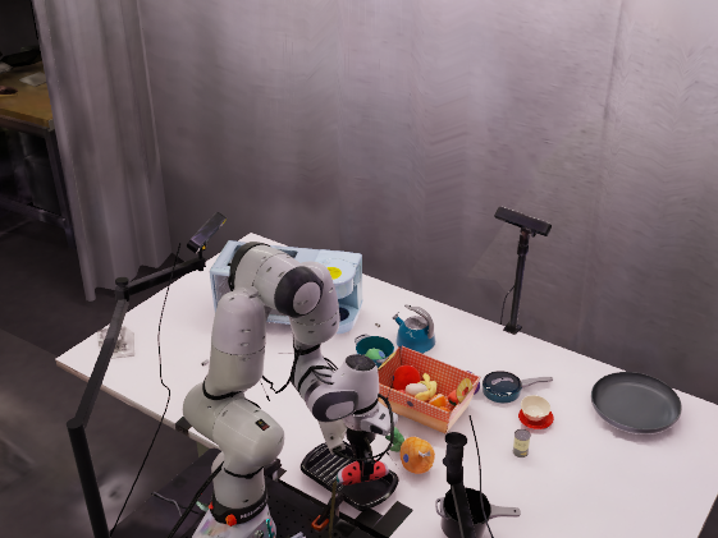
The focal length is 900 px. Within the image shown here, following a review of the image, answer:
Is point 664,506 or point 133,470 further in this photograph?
point 133,470

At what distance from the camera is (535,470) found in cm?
234.4

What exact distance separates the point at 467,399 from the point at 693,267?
3.173 feet

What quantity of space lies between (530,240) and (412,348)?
0.740 meters

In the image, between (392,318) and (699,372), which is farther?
(699,372)

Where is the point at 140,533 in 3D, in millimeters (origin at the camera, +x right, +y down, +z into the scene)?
(-516, 624, 2149)

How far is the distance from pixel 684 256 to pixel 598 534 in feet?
3.677

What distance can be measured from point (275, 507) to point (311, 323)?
0.554 meters

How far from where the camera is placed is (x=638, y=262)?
2.995 metres

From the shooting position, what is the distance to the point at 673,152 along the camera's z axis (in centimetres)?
275.1

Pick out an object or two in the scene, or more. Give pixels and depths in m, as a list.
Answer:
- blue kettle (424, 339): 2.747 m
- large dark grey pan (641, 399): 2.559 m
- orange plush pineapple (411, 456): 2.303 m

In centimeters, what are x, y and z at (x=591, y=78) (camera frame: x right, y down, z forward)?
(73.4, -60.1, 280.8)

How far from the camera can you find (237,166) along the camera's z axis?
12.616 feet

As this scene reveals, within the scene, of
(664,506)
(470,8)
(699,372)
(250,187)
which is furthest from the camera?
(250,187)

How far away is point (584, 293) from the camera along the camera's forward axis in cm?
320.8

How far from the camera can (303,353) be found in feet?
6.830

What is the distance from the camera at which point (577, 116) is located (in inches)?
114.05

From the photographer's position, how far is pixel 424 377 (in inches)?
100.46
